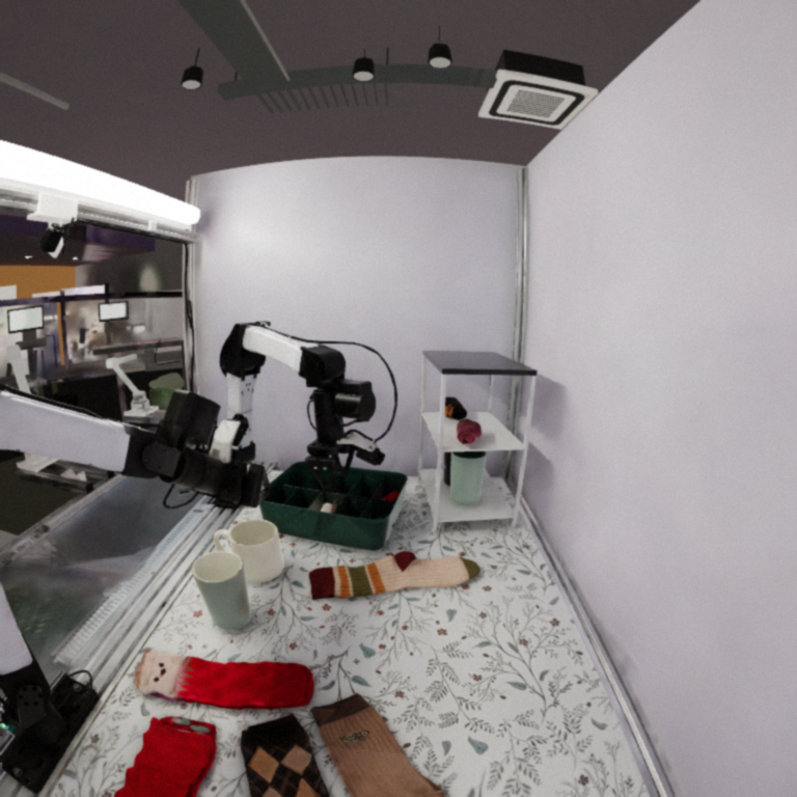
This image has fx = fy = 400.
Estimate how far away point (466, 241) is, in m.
1.053
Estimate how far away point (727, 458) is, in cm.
31.8
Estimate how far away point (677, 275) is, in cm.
40.5
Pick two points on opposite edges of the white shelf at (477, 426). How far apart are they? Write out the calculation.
Physical span ≈ 40.5 cm
Endpoints: (474, 520), (480, 351)
Span in the image = √((480 − 474)² + (520 − 351)²) = 169 px
